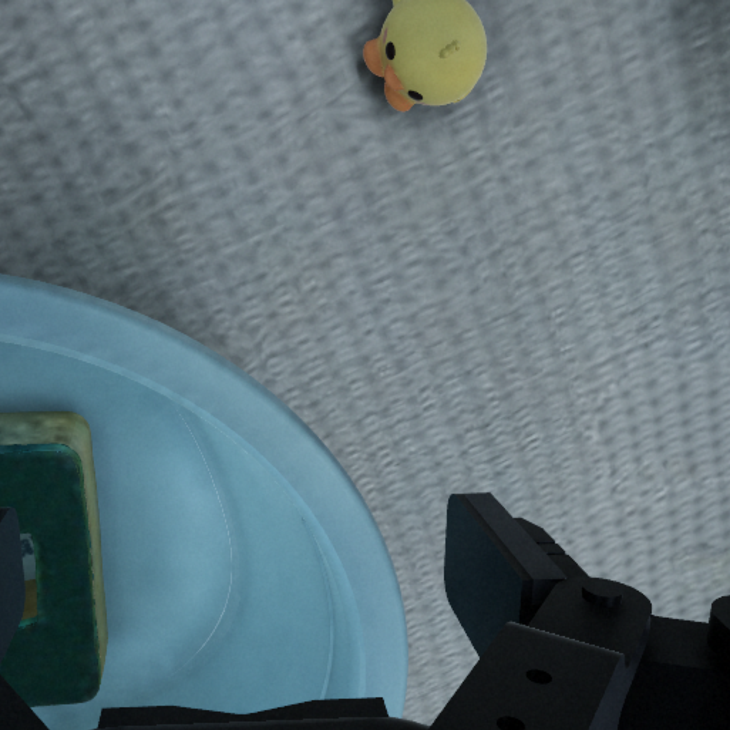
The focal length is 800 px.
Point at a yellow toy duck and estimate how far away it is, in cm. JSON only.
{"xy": [423, 40], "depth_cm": 22.8}
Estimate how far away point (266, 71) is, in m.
0.26
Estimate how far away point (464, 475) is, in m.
0.32
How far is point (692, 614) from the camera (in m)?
0.37
